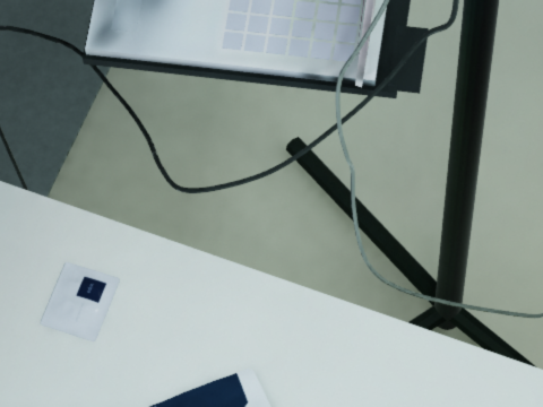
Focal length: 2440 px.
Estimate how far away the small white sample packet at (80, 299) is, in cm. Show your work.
Actual span ~ 6.3 cm
Edge pixels: (67, 333), (92, 269)
Span in the image = sqrt((92 - 67)**2 + (333 - 269)**2) = 69 px
Distance = focal length * actual span / span in the image = 2440 * 6.3 / 69 = 222.8 cm
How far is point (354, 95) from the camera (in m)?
3.043
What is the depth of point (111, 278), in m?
2.132
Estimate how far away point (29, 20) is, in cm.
310.9
